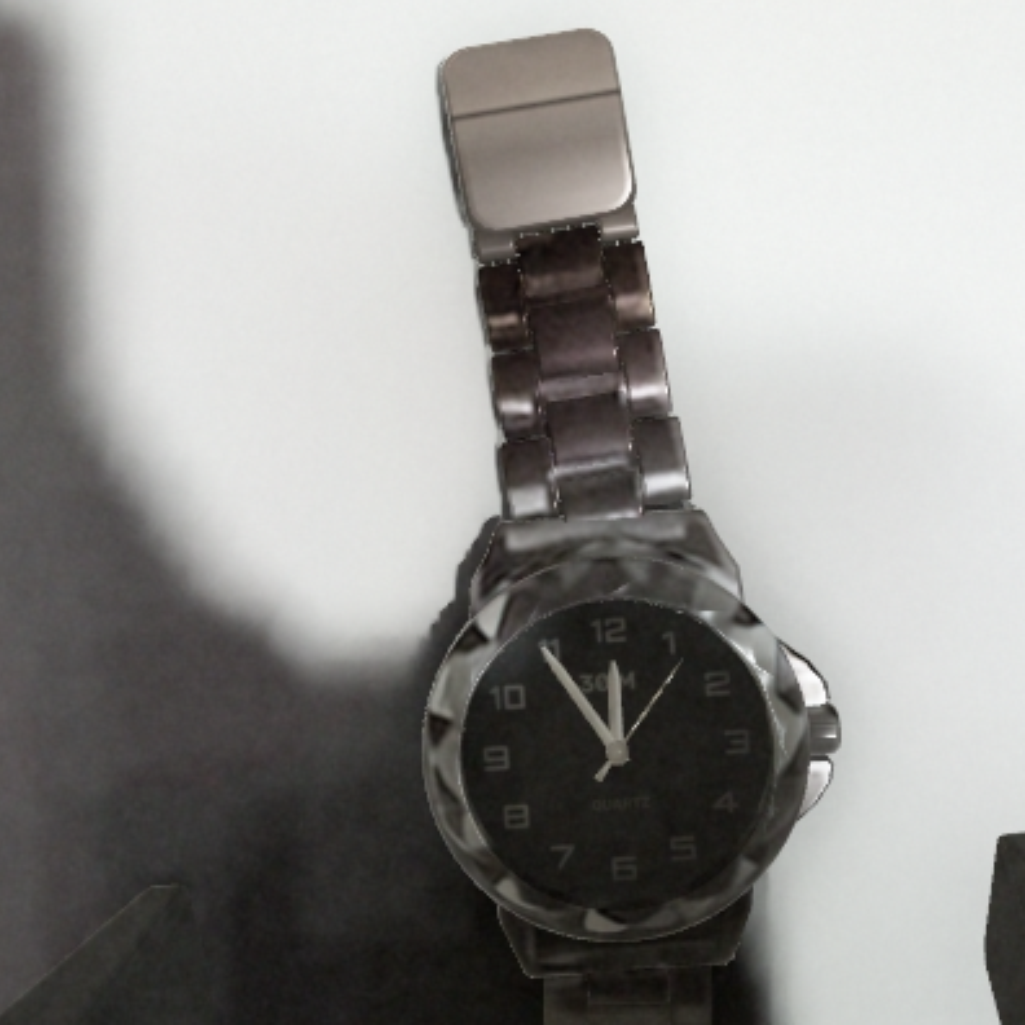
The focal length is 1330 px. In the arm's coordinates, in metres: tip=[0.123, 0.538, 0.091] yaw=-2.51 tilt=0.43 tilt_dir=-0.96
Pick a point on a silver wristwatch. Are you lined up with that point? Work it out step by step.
Silver wristwatch: at (591, 622)
Going straight down, the gripper lands at: (587, 800)
Error right in the image ≈ 0.001 m
Error up in the image ≈ 0.019 m
Image right, in the arm's axes = (cos(yaw), sin(yaw)) = (cos(-2.51), sin(-2.51)) = (-0.807, -0.590)
Image up, in the arm's axes = (-sin(yaw), cos(yaw)) = (0.590, -0.807)
Move = error right × image right + error up × image up = 0.001 × (-0.807, -0.590) + 0.019 × (0.590, -0.807) = (0.010, -0.016) m
New position = tip + move = (0.123, 0.538) + (0.010, -0.016) = (0.133, 0.522) m
Distance to move = √(0.010² + (-0.016)²) = 0.019 m
Lined up (within 0.02 m)? 0.019 < 0.02, so yes
